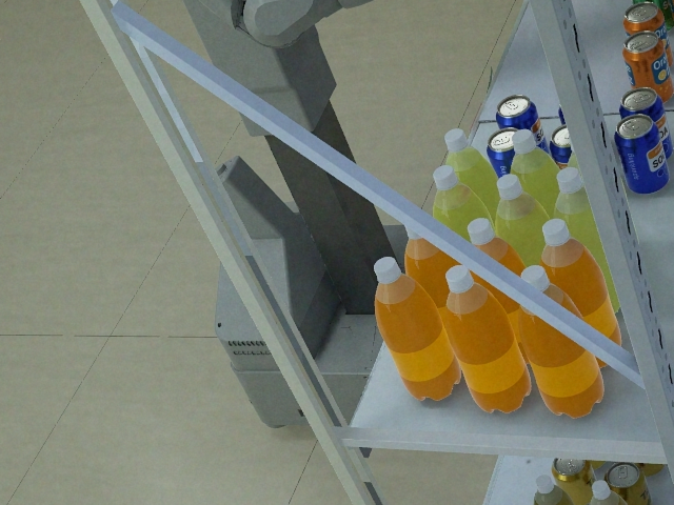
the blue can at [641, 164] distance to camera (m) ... 2.09
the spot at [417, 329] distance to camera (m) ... 1.87
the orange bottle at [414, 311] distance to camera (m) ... 1.86
